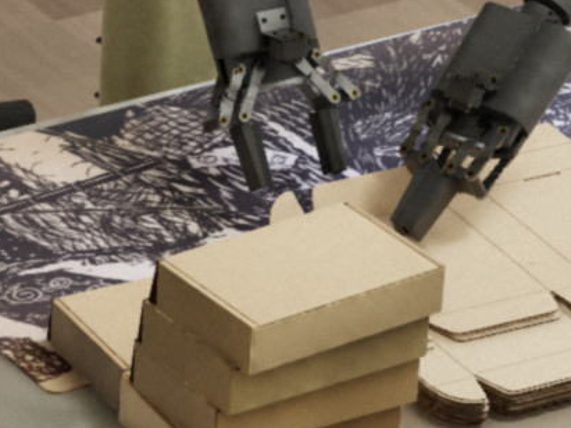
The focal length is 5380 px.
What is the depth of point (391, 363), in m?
4.155
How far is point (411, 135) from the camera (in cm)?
446.2
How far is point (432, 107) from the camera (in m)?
4.472
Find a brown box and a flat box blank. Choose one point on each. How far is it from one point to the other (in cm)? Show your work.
Brown box: at (239, 300), depth ≈ 406.4 cm
Flat box blank: at (552, 355), depth ≈ 431.0 cm
Offset in the image plane ≈ 24.6 cm
Depth offset = 431.0 − 406.4 = 24.6 cm
Total distance = √(offset in the image plane² + depth offset²) = √(24.6² + 24.6²) = 34.8 cm
